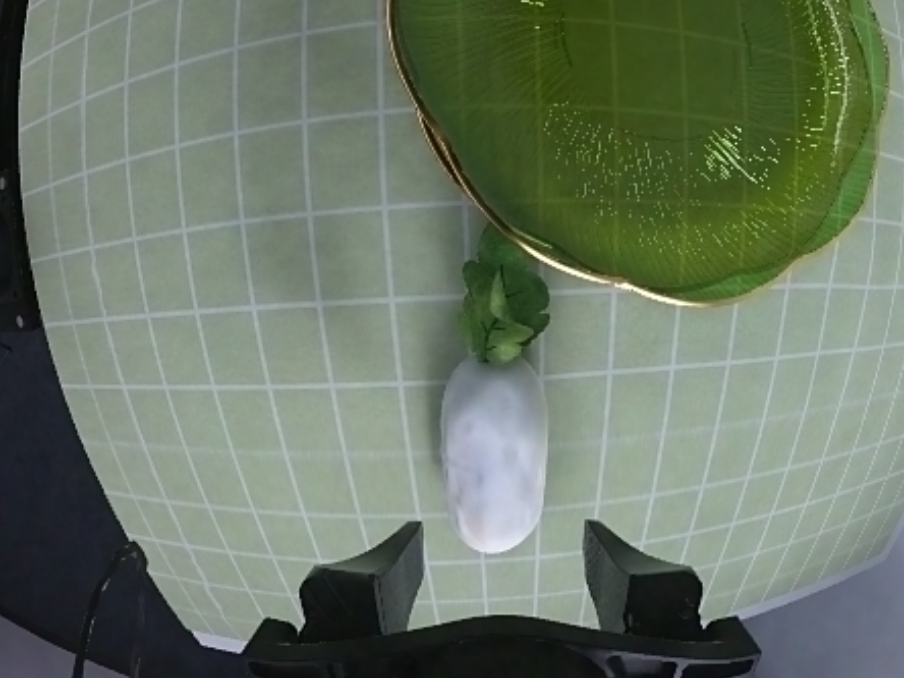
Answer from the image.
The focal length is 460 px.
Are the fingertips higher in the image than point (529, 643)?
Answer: Yes.
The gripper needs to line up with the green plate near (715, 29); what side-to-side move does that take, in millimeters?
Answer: right by 106
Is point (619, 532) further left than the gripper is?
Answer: No.
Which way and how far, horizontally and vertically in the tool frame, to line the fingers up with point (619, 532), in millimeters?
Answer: right by 84, down by 60
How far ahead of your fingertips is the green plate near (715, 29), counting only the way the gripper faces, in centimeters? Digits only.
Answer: 1.4
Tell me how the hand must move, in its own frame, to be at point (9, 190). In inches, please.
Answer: left by 13.5, up by 7.5, forward by 0.4
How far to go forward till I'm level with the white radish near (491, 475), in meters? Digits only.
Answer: 0.025
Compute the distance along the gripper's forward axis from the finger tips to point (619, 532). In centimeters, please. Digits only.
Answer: 10.7
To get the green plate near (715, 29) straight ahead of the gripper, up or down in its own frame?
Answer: up
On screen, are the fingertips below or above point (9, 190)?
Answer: Below.
